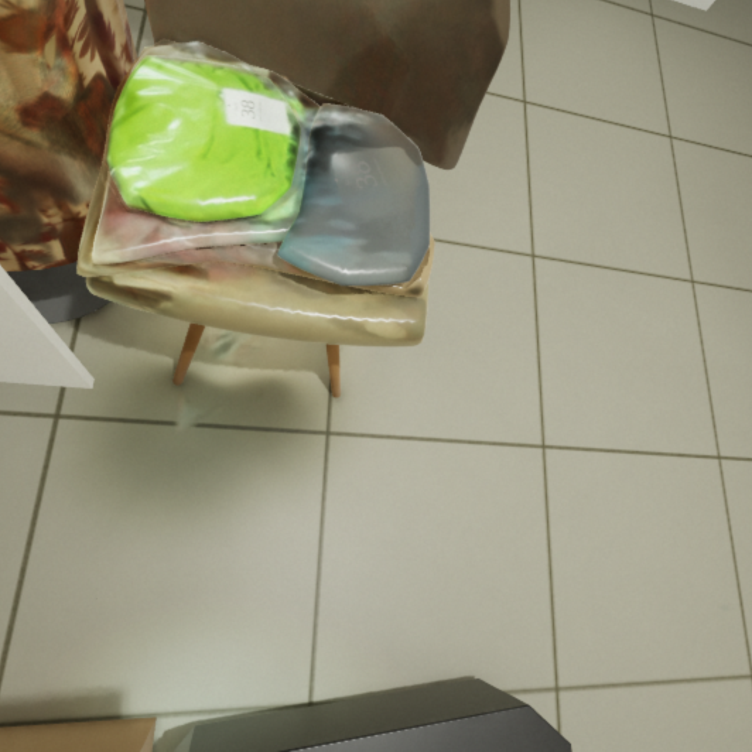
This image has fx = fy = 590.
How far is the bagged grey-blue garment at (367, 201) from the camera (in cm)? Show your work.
Real size: about 14.8 cm
Edge pixels: (304, 184), (429, 218)
Apparent size = sqrt((429 - 304)^2 + (218 - 184)^2) = 130 px
Distance from the camera = focal length * real size / apparent size = 590 * 14.8 / 130 = 67.2 cm
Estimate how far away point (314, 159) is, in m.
0.678
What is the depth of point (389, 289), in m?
0.706
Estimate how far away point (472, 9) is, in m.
0.831
